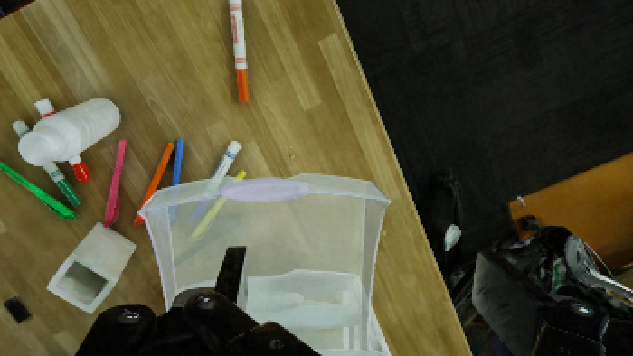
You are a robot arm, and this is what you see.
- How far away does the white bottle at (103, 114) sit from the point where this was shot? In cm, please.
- 49.1 centimeters
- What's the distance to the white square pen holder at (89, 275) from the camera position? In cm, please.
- 57.6 centimeters
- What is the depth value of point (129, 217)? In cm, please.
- 59.5 centimeters
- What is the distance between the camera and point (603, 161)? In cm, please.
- 154.5 centimeters
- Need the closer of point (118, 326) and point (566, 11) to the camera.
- point (118, 326)
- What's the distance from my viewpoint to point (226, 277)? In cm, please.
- 12.7 centimeters
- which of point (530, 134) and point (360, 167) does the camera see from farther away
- point (530, 134)
